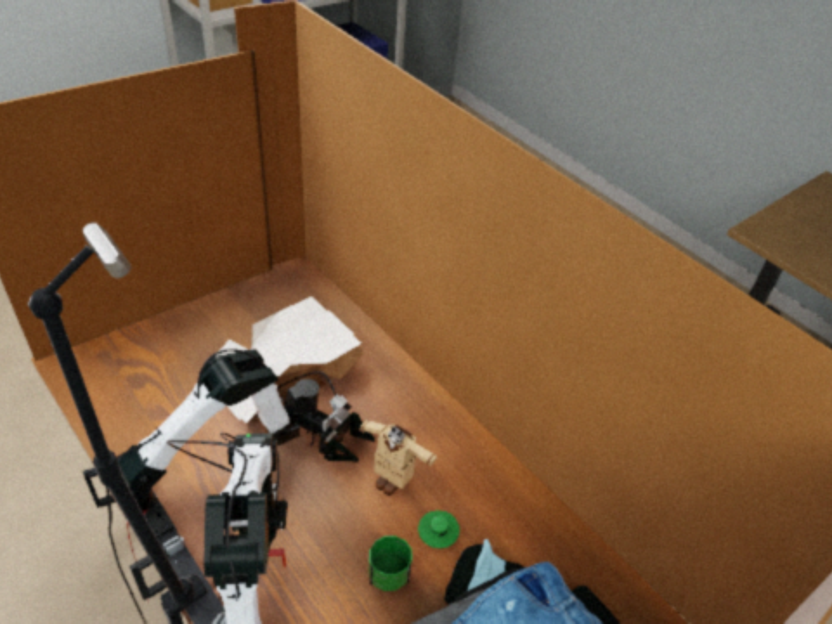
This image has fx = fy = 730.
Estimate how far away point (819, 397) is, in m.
1.11
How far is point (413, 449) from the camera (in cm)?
161.7
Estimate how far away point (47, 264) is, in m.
1.74
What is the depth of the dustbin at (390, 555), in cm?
146.0
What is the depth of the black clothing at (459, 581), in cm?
155.3
